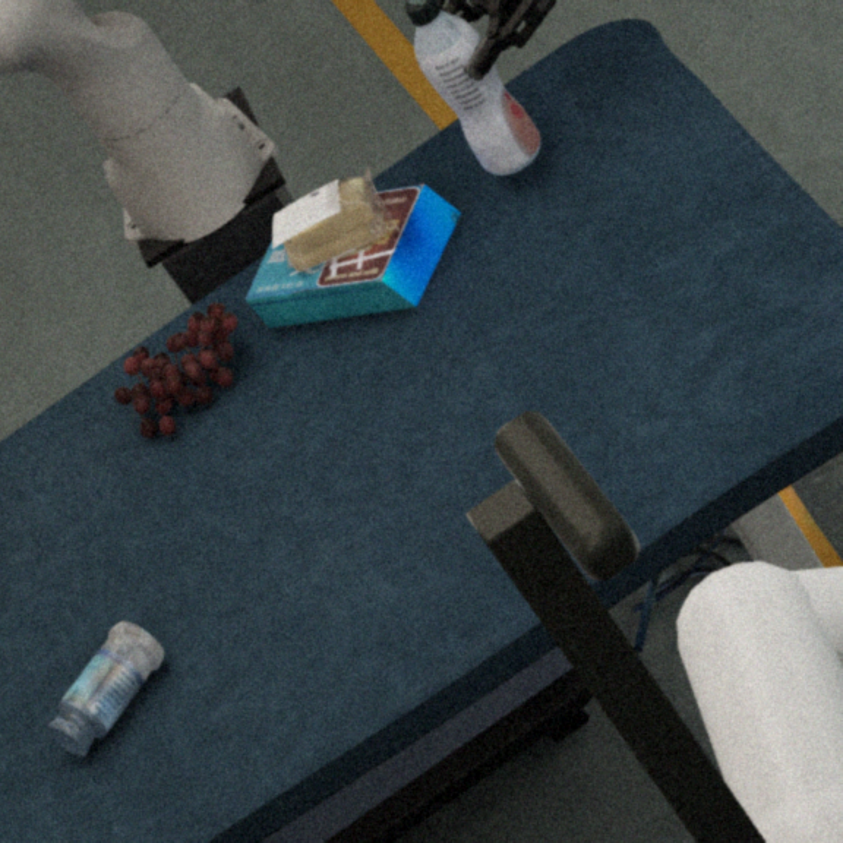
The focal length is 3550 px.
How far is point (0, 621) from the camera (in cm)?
343.6
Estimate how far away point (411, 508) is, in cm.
324.0
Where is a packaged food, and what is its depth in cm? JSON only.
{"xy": [312, 223], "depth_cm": 346.2}
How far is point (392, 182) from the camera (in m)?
3.611
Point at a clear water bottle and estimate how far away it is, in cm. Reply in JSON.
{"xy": [136, 650], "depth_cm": 323.2}
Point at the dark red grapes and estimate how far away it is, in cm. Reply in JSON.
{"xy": [199, 328], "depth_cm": 350.3}
